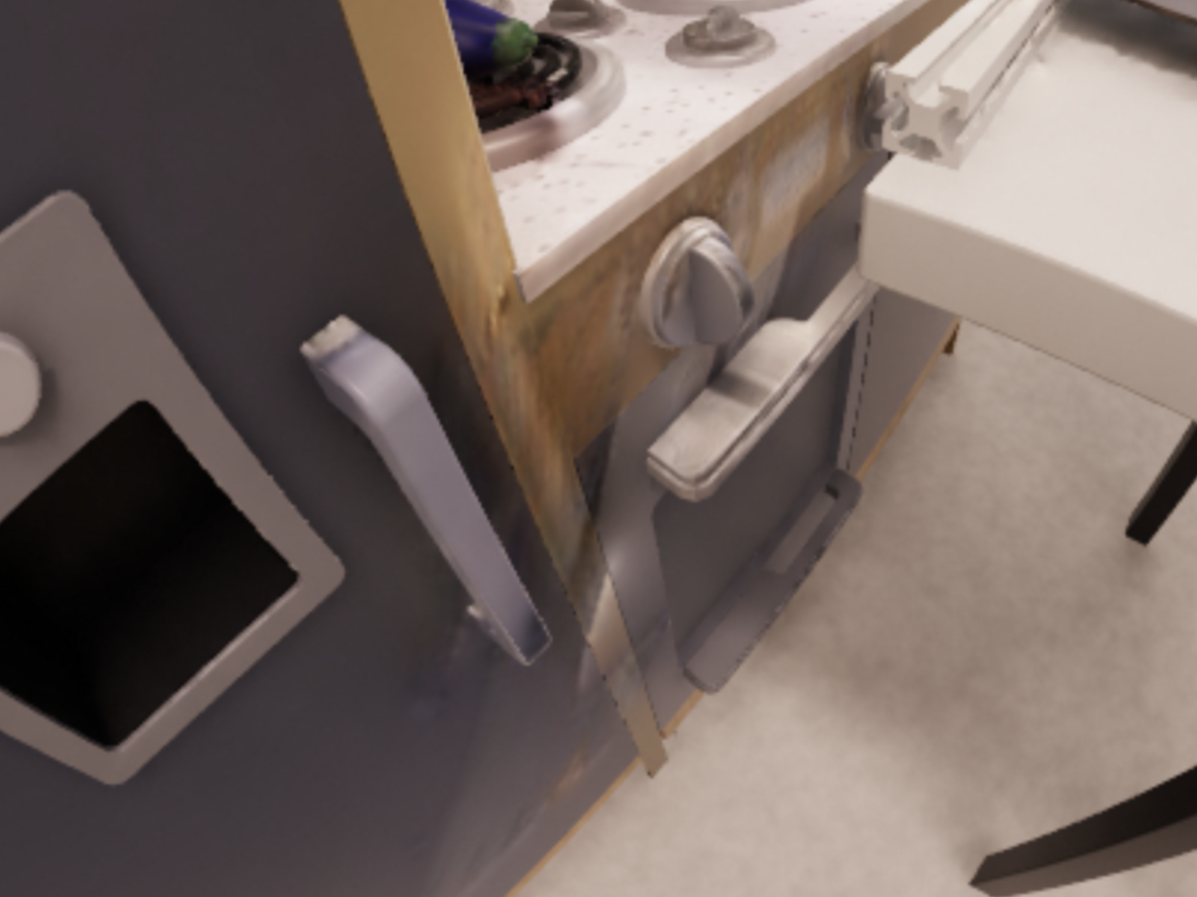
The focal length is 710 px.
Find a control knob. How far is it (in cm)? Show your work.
Pixel: (714, 295)
Opposite edges: (656, 286), (750, 286)
Size in pixels = 750 - 656 = 94 px
True size ≈ 3.6 cm
Depth = focal length · true size / size in pixels = 710 · 3.6 / 94 = 27.2 cm
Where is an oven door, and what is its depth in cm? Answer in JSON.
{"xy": [702, 553], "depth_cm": 47.2}
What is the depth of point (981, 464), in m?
0.806
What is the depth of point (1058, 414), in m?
0.832
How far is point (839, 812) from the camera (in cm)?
56.0
